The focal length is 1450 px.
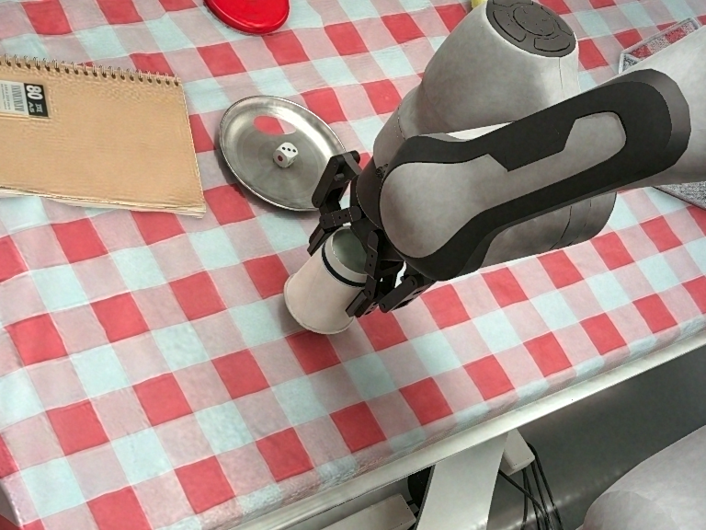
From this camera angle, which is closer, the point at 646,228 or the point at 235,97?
the point at 235,97

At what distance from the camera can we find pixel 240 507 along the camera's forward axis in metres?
1.180

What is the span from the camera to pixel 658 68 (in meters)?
0.847

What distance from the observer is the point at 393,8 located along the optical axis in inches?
63.30

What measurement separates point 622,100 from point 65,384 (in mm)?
538

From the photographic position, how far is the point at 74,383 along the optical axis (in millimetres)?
1172

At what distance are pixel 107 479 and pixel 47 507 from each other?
5.6 cm

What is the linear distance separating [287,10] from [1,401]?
1.862ft

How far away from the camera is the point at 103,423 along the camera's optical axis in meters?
1.165

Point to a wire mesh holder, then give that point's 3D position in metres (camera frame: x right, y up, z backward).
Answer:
[673, 28], at (0.373, 0.276, -1.690)

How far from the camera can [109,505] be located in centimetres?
113.0

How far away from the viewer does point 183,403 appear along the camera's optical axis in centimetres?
120.7

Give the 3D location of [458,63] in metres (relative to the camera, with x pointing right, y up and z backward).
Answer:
(0.075, 0.143, -1.030)

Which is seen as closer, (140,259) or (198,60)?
(140,259)

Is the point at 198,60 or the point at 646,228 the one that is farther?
the point at 646,228

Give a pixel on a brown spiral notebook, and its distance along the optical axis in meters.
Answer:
(83,142), 1.303 meters

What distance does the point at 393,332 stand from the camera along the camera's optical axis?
1.351 meters

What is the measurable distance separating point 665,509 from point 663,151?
0.210 m

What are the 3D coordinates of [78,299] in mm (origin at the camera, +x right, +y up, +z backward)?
(-230, -29, -1217)
